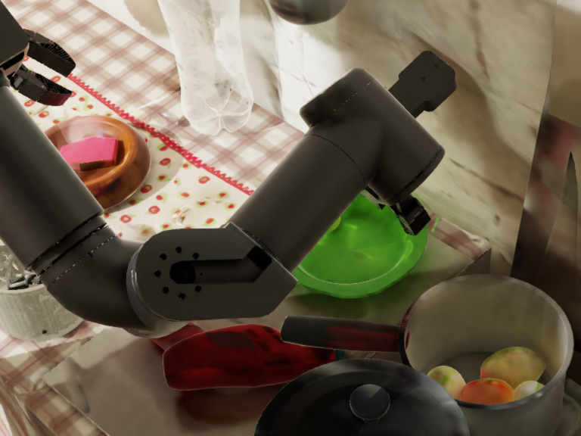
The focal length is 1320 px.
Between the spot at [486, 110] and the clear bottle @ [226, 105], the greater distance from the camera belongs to the clear bottle @ [226, 105].
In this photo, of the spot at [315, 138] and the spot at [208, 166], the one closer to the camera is the spot at [315, 138].
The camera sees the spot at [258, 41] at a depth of 1.89 m.
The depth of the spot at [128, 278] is 1.10 m.
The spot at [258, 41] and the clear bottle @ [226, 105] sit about 0.10 m from each other.
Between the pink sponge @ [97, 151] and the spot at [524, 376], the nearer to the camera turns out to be the spot at [524, 376].
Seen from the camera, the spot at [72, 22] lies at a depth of 2.19 m.
